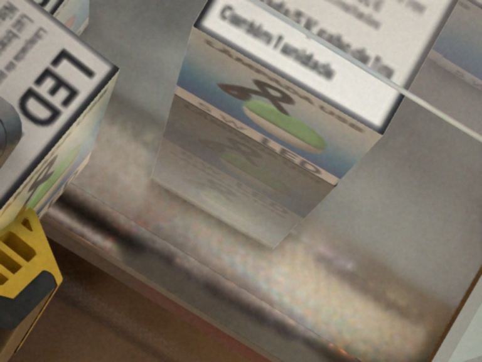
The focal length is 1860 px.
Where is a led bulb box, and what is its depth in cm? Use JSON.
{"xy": [213, 153], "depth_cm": 64.9}
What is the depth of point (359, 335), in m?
0.777
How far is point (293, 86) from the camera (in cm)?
50.2
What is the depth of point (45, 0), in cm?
68.9
